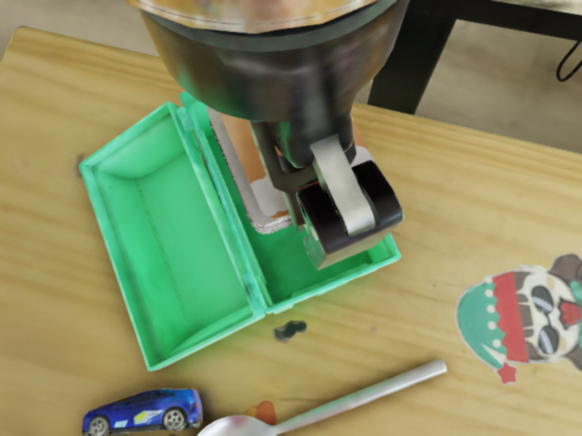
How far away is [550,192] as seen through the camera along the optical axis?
36.2 centimetres

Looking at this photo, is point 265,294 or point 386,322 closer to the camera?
point 265,294

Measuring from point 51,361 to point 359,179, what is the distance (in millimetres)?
262

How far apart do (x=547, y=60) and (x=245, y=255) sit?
4.595 feet

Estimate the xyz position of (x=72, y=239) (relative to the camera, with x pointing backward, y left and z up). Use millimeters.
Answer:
(-360, 145, -14)

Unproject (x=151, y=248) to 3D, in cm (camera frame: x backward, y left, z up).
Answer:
(-35.1, 9.0, -2.0)

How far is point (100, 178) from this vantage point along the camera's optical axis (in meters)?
0.35

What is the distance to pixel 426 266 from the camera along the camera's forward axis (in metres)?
0.35

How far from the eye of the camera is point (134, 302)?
325mm

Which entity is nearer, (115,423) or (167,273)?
(115,423)

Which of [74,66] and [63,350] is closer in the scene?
[63,350]

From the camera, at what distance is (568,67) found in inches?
55.99

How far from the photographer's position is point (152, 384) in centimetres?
33.5

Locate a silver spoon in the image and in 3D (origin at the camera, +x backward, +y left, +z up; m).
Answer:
(245, 425), at (-0.325, 0.027, -0.125)

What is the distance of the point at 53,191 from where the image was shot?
36.9cm

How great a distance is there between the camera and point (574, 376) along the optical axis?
0.33 metres

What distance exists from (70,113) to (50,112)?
1.5 centimetres
